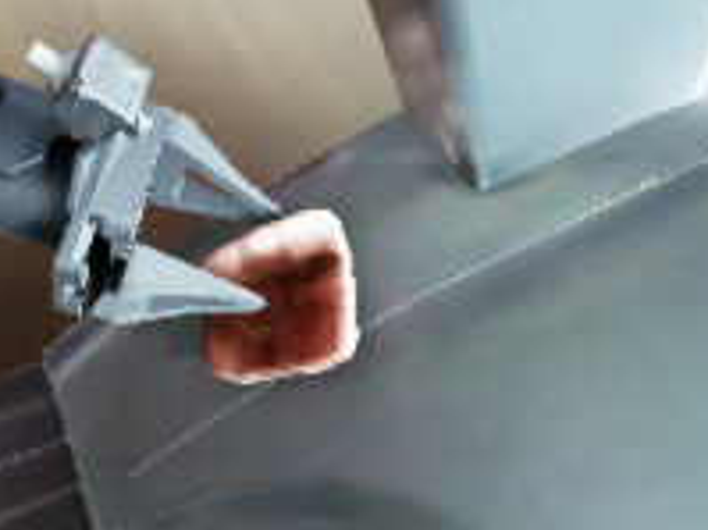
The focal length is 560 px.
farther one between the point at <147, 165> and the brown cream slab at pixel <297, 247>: brown cream slab at pixel <297, 247>
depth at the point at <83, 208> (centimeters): 23
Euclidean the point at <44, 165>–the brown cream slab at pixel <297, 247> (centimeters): 13
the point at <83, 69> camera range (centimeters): 18
